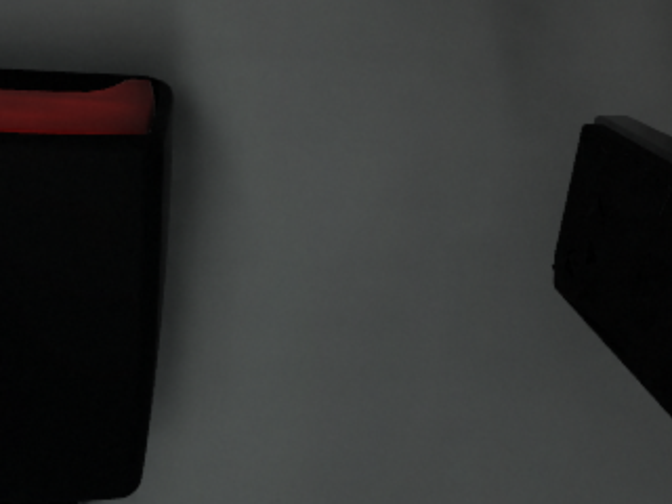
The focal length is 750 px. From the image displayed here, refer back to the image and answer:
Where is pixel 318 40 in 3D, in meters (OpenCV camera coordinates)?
(-0.003, -0.036, 0.127)

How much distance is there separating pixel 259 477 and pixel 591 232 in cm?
10.0

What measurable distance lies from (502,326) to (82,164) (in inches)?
3.76

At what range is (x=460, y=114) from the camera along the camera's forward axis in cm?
13.7

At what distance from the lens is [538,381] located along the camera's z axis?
0.167 metres

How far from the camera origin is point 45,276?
0.331 feet

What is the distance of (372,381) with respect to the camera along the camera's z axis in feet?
0.524

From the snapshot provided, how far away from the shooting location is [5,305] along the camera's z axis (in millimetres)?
102

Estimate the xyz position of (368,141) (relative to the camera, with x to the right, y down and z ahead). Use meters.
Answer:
(0.006, -0.020, 0.136)

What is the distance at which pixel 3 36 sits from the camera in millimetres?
116

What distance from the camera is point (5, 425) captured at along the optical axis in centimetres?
11.5

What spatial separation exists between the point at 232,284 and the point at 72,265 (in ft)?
0.153

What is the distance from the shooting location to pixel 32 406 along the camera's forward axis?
114 mm

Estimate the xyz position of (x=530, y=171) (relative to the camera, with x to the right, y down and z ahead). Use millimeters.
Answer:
(35, -16, 145)

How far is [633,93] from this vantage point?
14.1cm

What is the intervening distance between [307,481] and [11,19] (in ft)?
0.368
